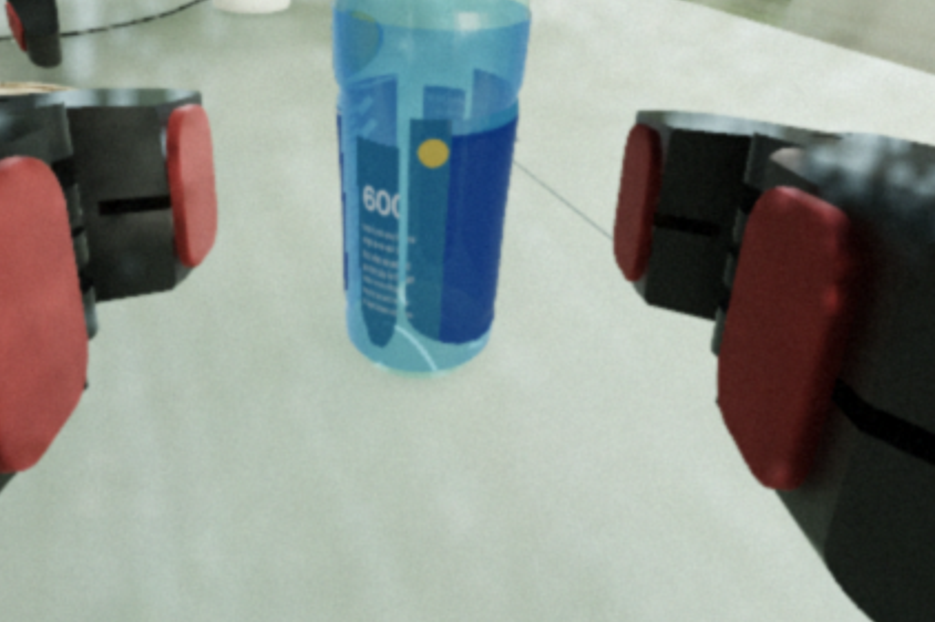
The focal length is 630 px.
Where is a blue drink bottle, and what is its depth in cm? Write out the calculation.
Location: (437, 209)
Endpoints: (337, 116), (516, 129)
Apparent size = sqrt((516 - 337)**2 + (129 - 116)**2) = 179 px
Actual size ~ 6.3 cm
Distance = focal length * actual size / apparent size = 630 * 6.3 / 179 = 22.2 cm
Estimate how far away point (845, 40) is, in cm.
128.3
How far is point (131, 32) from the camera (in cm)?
69.7
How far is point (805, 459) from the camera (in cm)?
6.8
